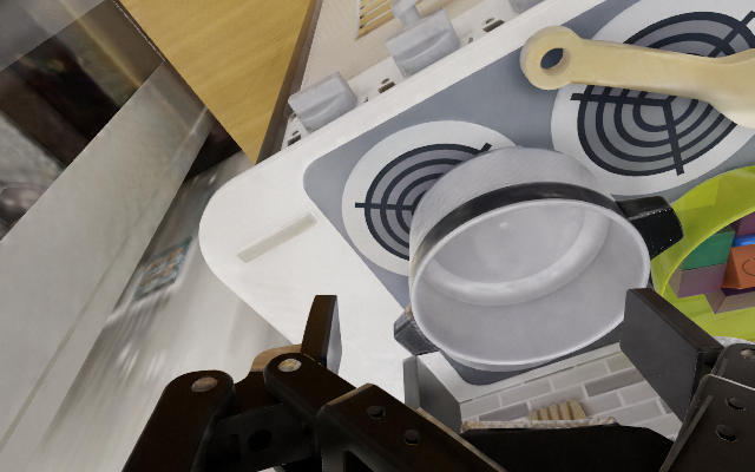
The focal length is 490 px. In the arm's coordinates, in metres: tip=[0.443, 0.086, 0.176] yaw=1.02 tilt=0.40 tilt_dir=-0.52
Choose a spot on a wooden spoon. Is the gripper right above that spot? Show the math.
Wooden spoon: pixel (730, 72)
Where the gripper would land: (432, 125)
Gap right in the image ≈ 0.141 m
Gap up in the image ≈ 0.029 m
Image right, in the arm's axes = (cos(yaw), sin(yaw)) = (cos(1.02), sin(1.02)) = (0.523, 0.852)
Image up, in the arm's axes = (-sin(yaw), cos(yaw)) = (-0.852, 0.523)
Move = gap right × image right + gap up × image up = 0.141 × (0.523, 0.852) + 0.029 × (-0.852, 0.523) = (0.049, 0.135) m
New position = tip + move = (0.443, 0.086) + (0.049, 0.135) = (0.492, 0.221) m
Length of the move = √(0.049² + 0.135²) = 0.144 m
Lined up (within 0.02 m)? 0.144 ≥ 0.02, so no
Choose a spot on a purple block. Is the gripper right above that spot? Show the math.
Purple block: pixel (680, 282)
Where the gripper would land: (432, 125)
Gap right in the image ≈ 0.154 m
Gap up in the image ≈ -0.098 m
Image right, in the arm's axes = (cos(yaw), sin(yaw)) = (cos(1.02), sin(1.02)) = (0.523, 0.852)
Image up, in the arm's axes = (-sin(yaw), cos(yaw)) = (-0.852, 0.523)
Move = gap right × image right + gap up × image up = 0.154 × (0.523, 0.852) + (-0.098) × (-0.852, 0.523) = (0.164, 0.080) m
New position = tip + move = (0.443, 0.086) + (0.164, 0.080) = (0.607, 0.166) m
Length of the move = √(0.164² + 0.080²) = 0.182 m
Lined up (within 0.02 m)? 0.182 ≥ 0.02, so no
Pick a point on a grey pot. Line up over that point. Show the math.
Grey pot: pixel (517, 274)
Where the gripper would land: (432, 125)
Gap right in the image ≈ 0.062 m
Gap up in the image ≈ -0.112 m
Image right, in the arm's axes = (cos(yaw), sin(yaw)) = (cos(1.02), sin(1.02)) = (0.523, 0.852)
Image up, in the arm's axes = (-sin(yaw), cos(yaw)) = (-0.852, 0.523)
Move = gap right × image right + gap up × image up = 0.062 × (0.523, 0.852) + (-0.112) × (-0.852, 0.523) = (0.128, -0.006) m
New position = tip + move = (0.443, 0.086) + (0.128, -0.006) = (0.571, 0.080) m
Length of the move = √(0.128² + (-0.006)²) = 0.128 m
Lined up before the move (within 0.02 m)? 0.128 ≥ 0.02, so no
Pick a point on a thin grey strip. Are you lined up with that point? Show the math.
Thin grey strip: pixel (262, 243)
Where the gripper would land: (432, 125)
Gap right in the image ≈ -0.104 m
Gap up in the image ≈ -0.077 m
Image right, in the arm's axes = (cos(yaw), sin(yaw)) = (cos(1.02), sin(1.02)) = (0.523, 0.852)
Image up, in the arm's axes = (-sin(yaw), cos(yaw)) = (-0.852, 0.523)
Move = gap right × image right + gap up × image up = -0.104 × (0.523, 0.852) + (-0.077) × (-0.852, 0.523) = (0.011, -0.129) m
New position = tip + move = (0.443, 0.086) + (0.011, -0.129) = (0.454, -0.043) m
Length of the move = √(0.011² + (-0.129)²) = 0.129 m
Lined up (within 0.02 m)? 0.129 ≥ 0.02, so no
